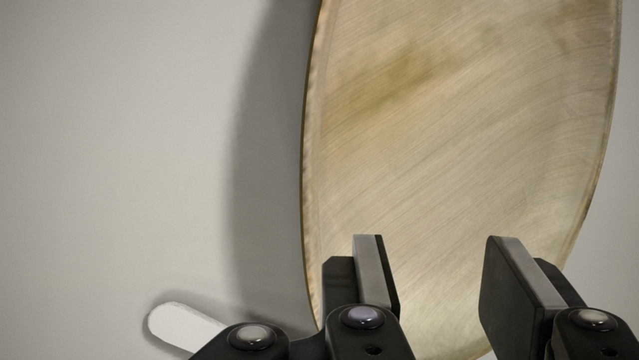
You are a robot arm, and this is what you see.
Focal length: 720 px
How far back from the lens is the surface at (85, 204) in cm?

Approximately 21.2 cm.

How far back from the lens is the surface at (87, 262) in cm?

Approximately 21.6 cm.

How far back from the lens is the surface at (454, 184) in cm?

Approximately 34.7 cm.

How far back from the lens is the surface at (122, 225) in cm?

Approximately 22.2 cm.

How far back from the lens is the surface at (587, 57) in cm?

Approximately 39.6 cm.

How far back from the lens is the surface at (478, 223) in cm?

Approximately 36.6 cm.

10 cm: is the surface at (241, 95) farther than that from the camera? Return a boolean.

True

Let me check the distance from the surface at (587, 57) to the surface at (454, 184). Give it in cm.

They're about 11.9 cm apart.

